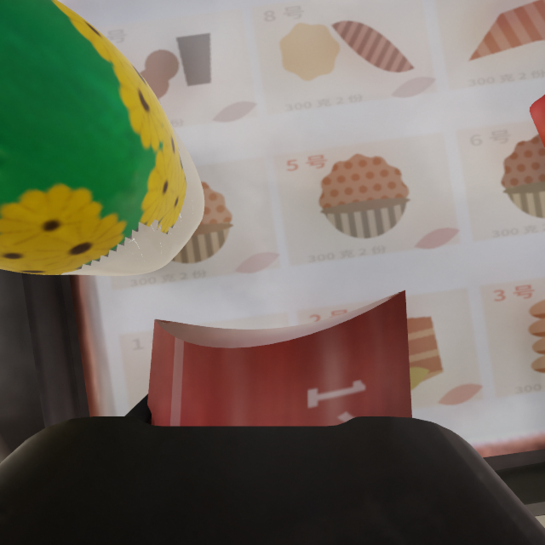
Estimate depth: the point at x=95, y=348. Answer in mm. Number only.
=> 207
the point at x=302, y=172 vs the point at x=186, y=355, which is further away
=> point at x=302, y=172
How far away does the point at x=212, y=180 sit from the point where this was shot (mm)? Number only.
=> 208
